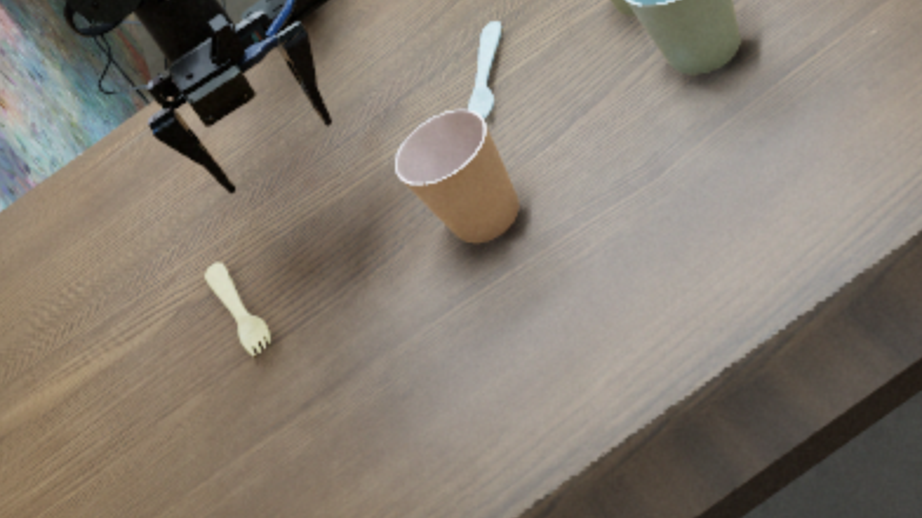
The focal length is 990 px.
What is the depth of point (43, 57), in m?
2.258
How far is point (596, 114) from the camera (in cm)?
79.8
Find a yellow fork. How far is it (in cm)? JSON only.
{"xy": [226, 293], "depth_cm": 87.0}
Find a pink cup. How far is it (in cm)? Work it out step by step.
Pixel: (459, 147)
Endpoints: (421, 125), (510, 224)
Apparent span = √((510 - 421)² + (224 - 125)²) = 133 px
Actual span ≈ 10.2 cm
Depth = focal length · actual span / apparent span = 990 · 10.2 / 133 = 75.9 cm
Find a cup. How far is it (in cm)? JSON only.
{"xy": [680, 24], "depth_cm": 72.4}
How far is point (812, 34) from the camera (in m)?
0.734
